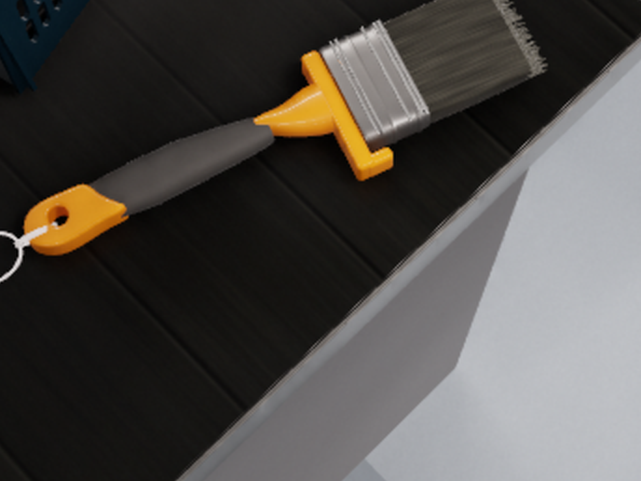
Which is farther away in this picture, the spot at column 466, row 219 or the spot at column 422, row 288?
The more distant is the spot at column 422, row 288.
So which is further, the spot at column 539, row 233 or the spot at column 105, row 220?
The spot at column 539, row 233 is further.
The spot at column 459, row 375 — depth? A rough figure will do.
Approximately 127 cm.
How far does the spot at column 189, row 213 sit from the spot at column 466, row 219? A rough figure will do.
Just about 12 cm.
Work out how far the spot at column 215, row 211 is from the camera's viewpoint. A rough figure will do.
About 60 cm.
If you stretched a string from the spot at column 422, row 288 straight to the spot at column 459, row 375, how long would it be? A rough figure will do.
Close to 48 cm.
